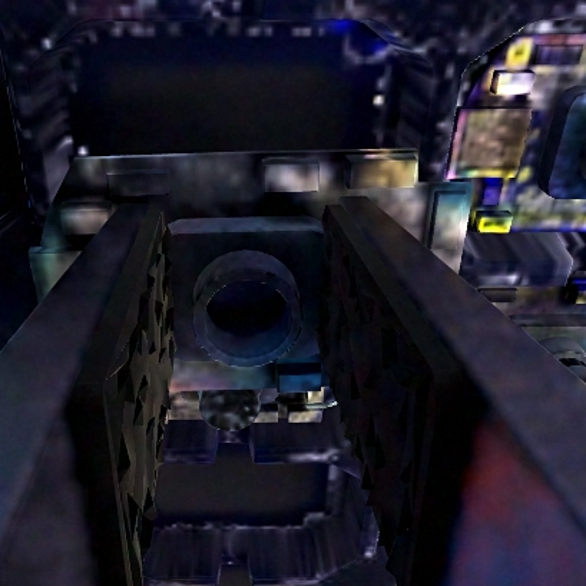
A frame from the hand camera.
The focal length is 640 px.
Input: Which of point x=264, y=53 and point x=188, y=434 is at the greater distance from the camera?
Output: point x=188, y=434
Input: If you measured from the camera, would point x=427, y=257 or point x=22, y=195 be closer?
Output: point x=427, y=257
Input: Tell me the distance from the viewpoint to point x=40, y=122. I need it in cm. Leave out the unit.
Output: 12.5
Input: Tell me how far into the scene point x=470, y=311 sits, measured from the camera. I need it in cm. Leave out the unit.
Output: 5.3
Input: Depth estimate for point x=85, y=430, please. I need it in cm. Leave out the unit.
Output: 4.2
